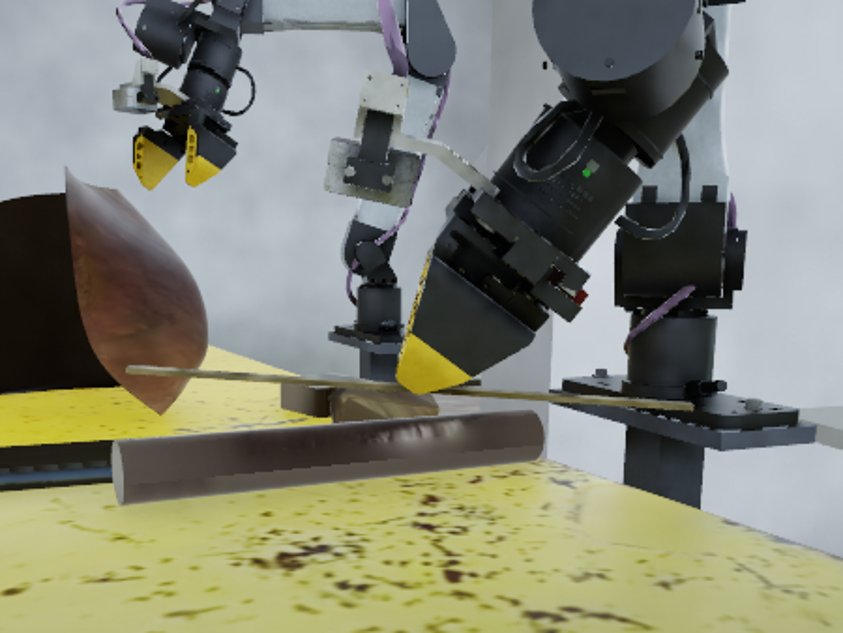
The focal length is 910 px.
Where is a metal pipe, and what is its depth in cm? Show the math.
Pixel: (255, 454)
Opposite edges: (325, 423), (331, 482)
Apparent size = sqrt((331 - 325)^2 + (482 - 423)^2) = 59 px
Actual size: about 2.9 cm
Distance = focal length * actual size / apparent size = 910 * 2.9 / 59 = 44.7 cm
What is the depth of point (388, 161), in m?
0.411
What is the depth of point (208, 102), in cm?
112.9
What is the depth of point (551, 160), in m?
0.397
